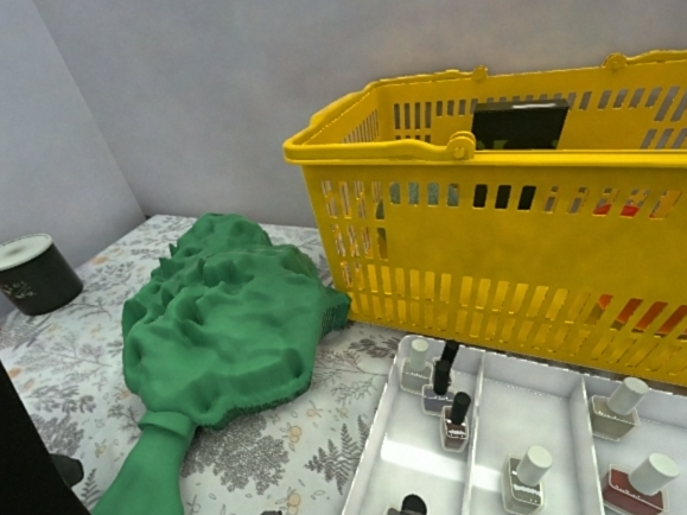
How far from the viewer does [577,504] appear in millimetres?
250

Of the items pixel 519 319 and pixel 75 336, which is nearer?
pixel 519 319

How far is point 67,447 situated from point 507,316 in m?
0.476

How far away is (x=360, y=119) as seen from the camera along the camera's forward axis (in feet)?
1.522

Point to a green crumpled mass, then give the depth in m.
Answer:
(245, 301), 0.342 m

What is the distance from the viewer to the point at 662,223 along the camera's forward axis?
9.68 inches

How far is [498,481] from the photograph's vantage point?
26.5 centimetres

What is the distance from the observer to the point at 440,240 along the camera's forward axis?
0.308 m

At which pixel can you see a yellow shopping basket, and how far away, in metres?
[539, 294], 0.434 metres

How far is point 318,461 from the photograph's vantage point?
0.286 meters

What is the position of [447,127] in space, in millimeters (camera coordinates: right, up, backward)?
(154, 193, -534)

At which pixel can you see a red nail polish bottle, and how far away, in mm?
(621, 495), 234 mm

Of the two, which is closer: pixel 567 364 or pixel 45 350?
pixel 567 364

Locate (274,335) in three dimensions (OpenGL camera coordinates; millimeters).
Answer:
(-74, -83, -330)

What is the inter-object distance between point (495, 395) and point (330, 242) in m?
0.226

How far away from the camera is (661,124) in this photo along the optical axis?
45.8 centimetres

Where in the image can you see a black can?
[55, 285]

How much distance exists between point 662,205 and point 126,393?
0.747m

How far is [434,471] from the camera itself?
27.3 cm

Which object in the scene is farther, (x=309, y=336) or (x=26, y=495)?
(x=309, y=336)

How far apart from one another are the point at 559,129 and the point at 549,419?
329 millimetres
